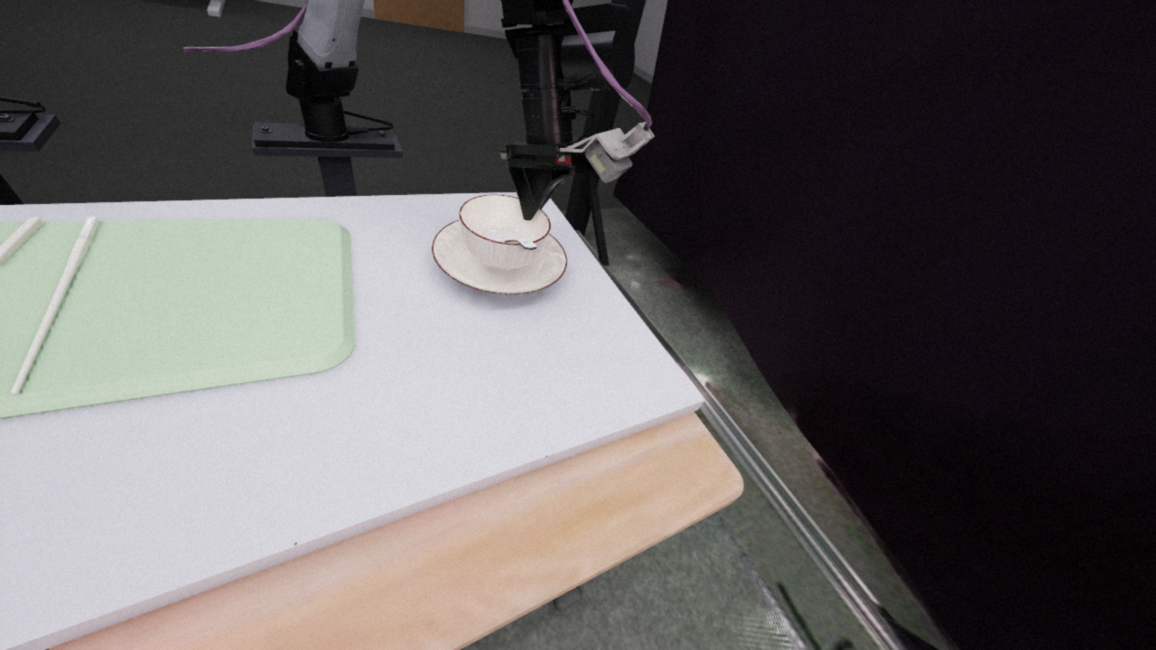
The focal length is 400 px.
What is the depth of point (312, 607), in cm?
28.3
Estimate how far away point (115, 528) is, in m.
0.275
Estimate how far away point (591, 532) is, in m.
0.360
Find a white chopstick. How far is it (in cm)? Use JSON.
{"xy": [78, 255], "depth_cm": 40.5}
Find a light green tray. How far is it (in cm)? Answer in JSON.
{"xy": [270, 308], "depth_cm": 41.8}
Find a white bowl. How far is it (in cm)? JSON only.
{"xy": [477, 218], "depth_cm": 55.1}
